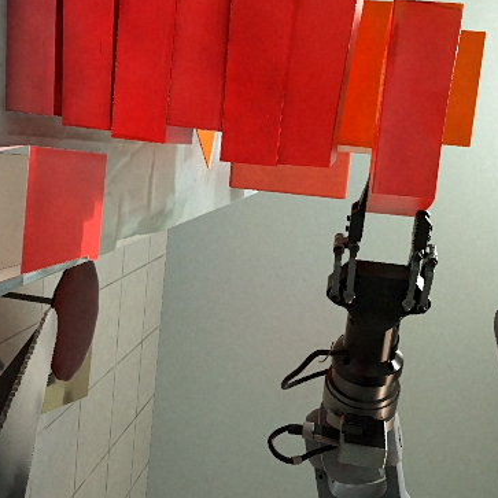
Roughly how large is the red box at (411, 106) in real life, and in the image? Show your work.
Real span: about 17.1 cm
Edges: (395, 215), (427, 1)
Apparent span = sqrt((427 - 395)^2 + (215 - 1)^2) = 216 px
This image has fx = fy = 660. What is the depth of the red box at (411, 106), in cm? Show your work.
Depth = focal length * real span / apparent span = 660 * 17.1 / 216 = 52.3 cm
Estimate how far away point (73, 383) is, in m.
1.515
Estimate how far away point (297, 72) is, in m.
0.508
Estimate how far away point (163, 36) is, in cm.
51.8
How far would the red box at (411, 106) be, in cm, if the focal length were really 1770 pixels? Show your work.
Depth = focal length * real span / apparent span = 1770 * 17.1 / 216 = 140.1 cm
